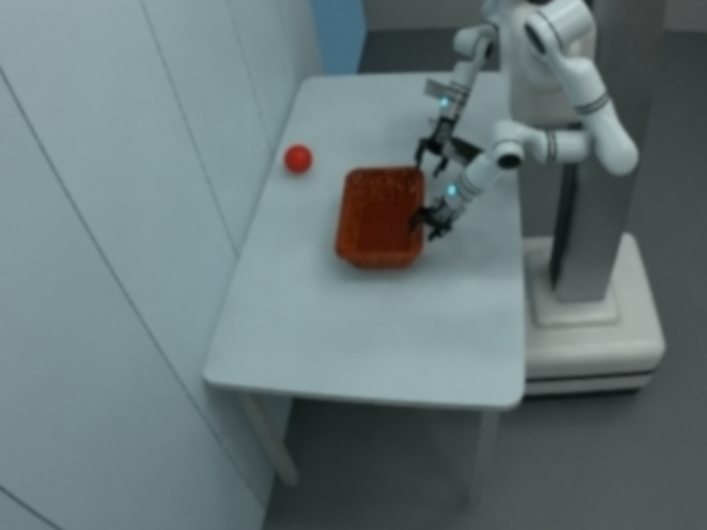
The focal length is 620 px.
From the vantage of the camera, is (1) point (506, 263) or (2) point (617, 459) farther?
(2) point (617, 459)

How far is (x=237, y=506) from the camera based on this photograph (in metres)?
1.586

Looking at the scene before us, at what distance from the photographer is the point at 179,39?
117.7 centimetres

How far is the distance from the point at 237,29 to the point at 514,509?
5.212 ft

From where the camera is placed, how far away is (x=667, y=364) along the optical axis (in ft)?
6.586

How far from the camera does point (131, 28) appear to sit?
986 mm

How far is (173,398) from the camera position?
1201mm

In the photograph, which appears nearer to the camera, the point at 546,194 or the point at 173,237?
the point at 173,237

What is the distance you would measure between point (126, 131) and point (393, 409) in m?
1.383

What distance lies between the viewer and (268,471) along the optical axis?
1849 mm

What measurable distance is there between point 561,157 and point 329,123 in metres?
0.943

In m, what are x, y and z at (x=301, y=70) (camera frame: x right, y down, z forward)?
(-0.174, -0.692, 2.133)

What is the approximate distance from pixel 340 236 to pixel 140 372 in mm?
578

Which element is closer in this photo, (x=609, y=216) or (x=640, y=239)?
(x=609, y=216)

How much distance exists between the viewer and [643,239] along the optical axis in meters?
2.385

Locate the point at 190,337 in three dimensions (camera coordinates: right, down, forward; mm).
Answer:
(-342, 156, 1280)

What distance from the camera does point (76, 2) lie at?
0.818m
